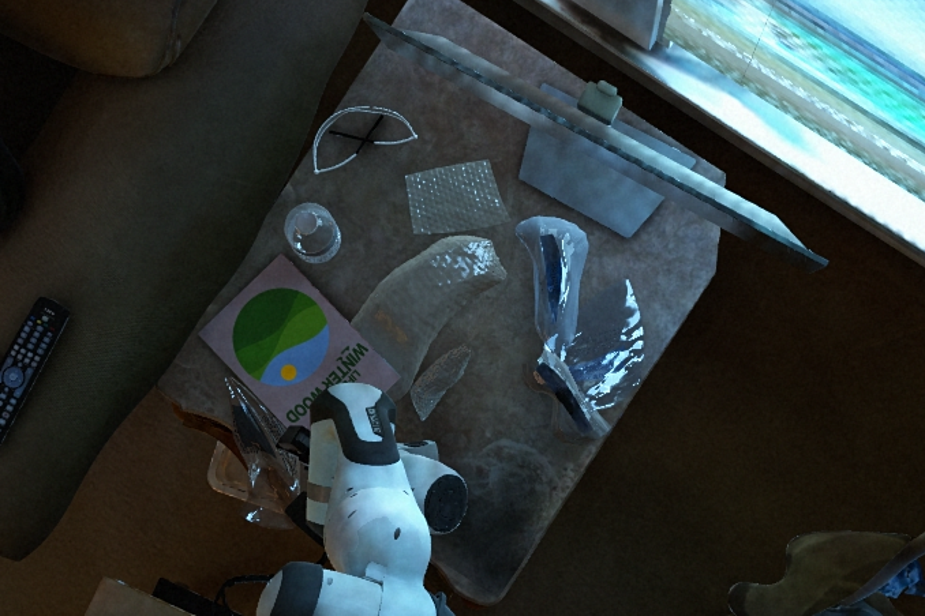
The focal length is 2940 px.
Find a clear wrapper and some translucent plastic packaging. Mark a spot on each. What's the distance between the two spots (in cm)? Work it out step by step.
Clear wrapper: at (610, 341), depth ≈ 382.9 cm
Translucent plastic packaging: at (416, 299), depth ≈ 379.4 cm
Offset across the image ≈ 25.7 cm
Depth offset = 382.9 - 379.4 = 3.5 cm
Total distance = sqrt(offset across the image^2 + depth offset^2) = sqrt(25.7^2 + 3.5^2) = 25.9 cm
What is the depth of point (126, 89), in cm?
374.7
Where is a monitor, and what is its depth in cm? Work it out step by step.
Position in the image: (620, 192)
Opposite edges: (364, 20), (815, 271)
Apparent size = sqrt((815 - 364)^2 + (271 - 20)^2) = 516 px
Real size ≈ 63.2 cm
Distance = focal length * real size / apparent size = 2940 * 63.2 / 516 = 360.1 cm
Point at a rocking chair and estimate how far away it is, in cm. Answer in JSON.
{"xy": [846, 564], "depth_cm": 368.1}
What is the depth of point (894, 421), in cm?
437.4
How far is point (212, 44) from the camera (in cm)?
373.7
